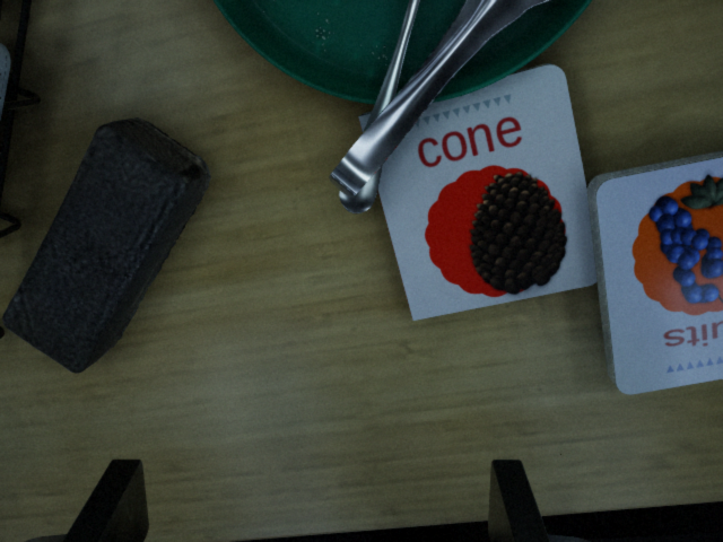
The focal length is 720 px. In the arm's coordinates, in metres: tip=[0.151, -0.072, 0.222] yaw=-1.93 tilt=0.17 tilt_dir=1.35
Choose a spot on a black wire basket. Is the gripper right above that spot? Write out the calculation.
Black wire basket: pixel (33, 97)
Spot straight below the gripper: (398, 271)
Gap right in the picture ≈ -0.178 m
Gap up in the picture ≈ 0.081 m
Picture right, in the arm's axes = (cos(yaw), sin(yaw)) = (cos(-1.93), sin(-1.93)) = (-0.352, -0.936)
Picture up, in the arm's axes = (-sin(yaw), cos(yaw)) = (0.936, -0.352)
Move = gap right · picture right + gap up · picture up = -0.178 · (-0.352, -0.936) + 0.081 · (0.936, -0.352) = (0.138, 0.138) m
Target = tip + move = (0.151, -0.072) + (0.138, 0.138) = (0.289, 0.066) m
Length of the move = √(0.138² + 0.138²) = 0.195 m
Lined up (within 0.02 m)? 0.195 ≥ 0.02, so no
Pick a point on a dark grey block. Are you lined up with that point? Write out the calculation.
Dark grey block: pixel (130, 212)
Spot straight below the gripper: (398, 271)
Gap right in the picture ≈ -0.121 m
Gap up in the picture ≈ 0.032 m
Picture right, in the arm's axes = (cos(yaw), sin(yaw)) = (cos(-1.93), sin(-1.93)) = (-0.352, -0.936)
Picture up, in the arm's axes = (-sin(yaw), cos(yaw)) = (0.936, -0.352)
Move = gap right · picture right + gap up · picture up = -0.121 · (-0.352, -0.936) + 0.032 · (0.936, -0.352) = (0.073, 0.102) m
Target = tip + move = (0.151, -0.072) + (0.073, 0.102) = (0.224, 0.030) m
Length of the move = √(0.073² + 0.102²) = 0.125 m
Lined up (within 0.02 m)? 0.125 ≥ 0.02, so no
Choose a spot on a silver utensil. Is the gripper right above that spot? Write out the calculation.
Silver utensil: pixel (363, 165)
Spot straight below the gripper: (398, 271)
Gap right in the picture ≈ -0.010 m
Gap up in the picture ≈ 0.058 m
Picture right, in the arm's axes = (cos(yaw), sin(yaw)) = (cos(-1.93), sin(-1.93)) = (-0.352, -0.936)
Picture up, in the arm's axes = (-sin(yaw), cos(yaw)) = (0.936, -0.352)
Move = gap right · picture right + gap up · picture up = -0.010 · (-0.352, -0.936) + 0.058 · (0.936, -0.352) = (0.058, -0.011) m
Target = tip + move = (0.151, -0.072) + (0.058, -0.011) = (0.209, -0.083) m
Length of the move = √(0.058² + (-0.011)²) = 0.059 m
Lined up (within 0.02 m)? 0.059 ≥ 0.02, so no
